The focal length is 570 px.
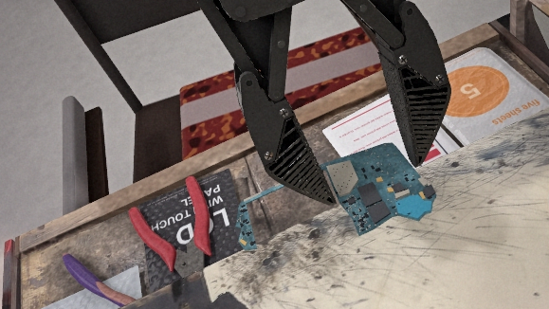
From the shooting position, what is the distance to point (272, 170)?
0.297m

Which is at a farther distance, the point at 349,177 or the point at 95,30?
the point at 95,30

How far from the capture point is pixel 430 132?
1.010ft

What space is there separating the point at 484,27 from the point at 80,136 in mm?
616

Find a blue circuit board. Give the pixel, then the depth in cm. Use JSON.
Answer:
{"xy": [380, 170], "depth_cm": 33.1}

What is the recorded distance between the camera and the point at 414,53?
0.282m

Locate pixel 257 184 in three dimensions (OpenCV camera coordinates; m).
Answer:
(-0.016, 0.028, 0.541)

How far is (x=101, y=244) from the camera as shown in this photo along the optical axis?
21.77 inches

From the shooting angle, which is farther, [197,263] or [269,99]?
[197,263]

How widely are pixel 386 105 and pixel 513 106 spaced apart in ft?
0.379

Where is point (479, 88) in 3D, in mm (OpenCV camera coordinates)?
(191, -62, 517)

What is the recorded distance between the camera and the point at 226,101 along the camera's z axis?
1.035 meters

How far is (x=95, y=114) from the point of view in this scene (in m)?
0.964

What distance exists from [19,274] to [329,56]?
0.653 m

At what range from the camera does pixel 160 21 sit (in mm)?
1039

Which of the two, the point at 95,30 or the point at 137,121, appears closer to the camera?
the point at 95,30

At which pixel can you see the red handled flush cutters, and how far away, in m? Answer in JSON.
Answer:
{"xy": [173, 259], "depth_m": 0.499}

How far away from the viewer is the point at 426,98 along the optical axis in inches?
11.74

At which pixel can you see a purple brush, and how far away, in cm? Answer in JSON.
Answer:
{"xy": [86, 280], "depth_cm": 50.6}

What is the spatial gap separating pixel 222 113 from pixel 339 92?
471 millimetres
